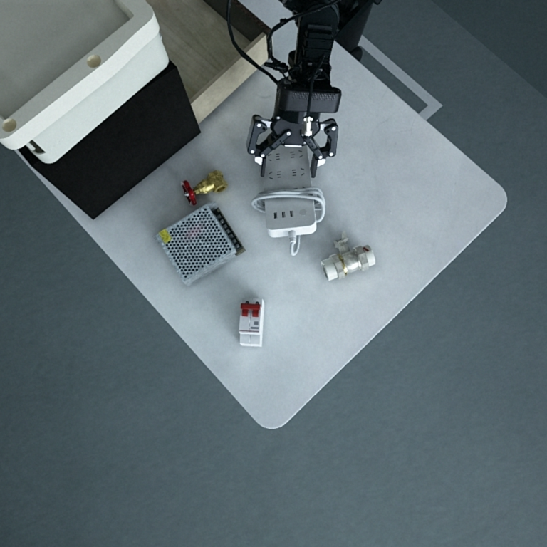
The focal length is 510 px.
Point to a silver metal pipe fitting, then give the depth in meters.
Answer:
(348, 263), 0.859 meters

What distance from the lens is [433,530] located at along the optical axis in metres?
1.480

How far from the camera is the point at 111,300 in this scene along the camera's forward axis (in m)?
1.667

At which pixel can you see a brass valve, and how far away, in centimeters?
[219,184], 91.4 centimeters

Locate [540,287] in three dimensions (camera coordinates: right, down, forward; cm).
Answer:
(85.7, 4.4, 162.0)

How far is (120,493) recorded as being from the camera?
1.536m

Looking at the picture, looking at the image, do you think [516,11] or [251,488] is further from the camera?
[516,11]

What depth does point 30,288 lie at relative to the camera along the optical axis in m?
1.688

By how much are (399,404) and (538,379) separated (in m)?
0.434

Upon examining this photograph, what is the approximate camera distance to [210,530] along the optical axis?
150.4 centimetres

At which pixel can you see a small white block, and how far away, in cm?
[250,311], 82.1 cm

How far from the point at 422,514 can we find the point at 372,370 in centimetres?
43.8

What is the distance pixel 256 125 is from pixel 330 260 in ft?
0.831

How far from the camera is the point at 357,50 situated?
1335mm

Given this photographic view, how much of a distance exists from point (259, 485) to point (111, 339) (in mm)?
654

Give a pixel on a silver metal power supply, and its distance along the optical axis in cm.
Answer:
[206,247], 87.6 cm

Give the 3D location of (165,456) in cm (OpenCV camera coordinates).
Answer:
(-33.2, 56.1, 155.4)

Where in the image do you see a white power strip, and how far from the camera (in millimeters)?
(290, 214), 855 millimeters

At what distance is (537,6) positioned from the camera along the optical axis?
1.842m

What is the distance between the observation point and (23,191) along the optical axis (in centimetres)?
176.4

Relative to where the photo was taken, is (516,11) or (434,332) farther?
(516,11)
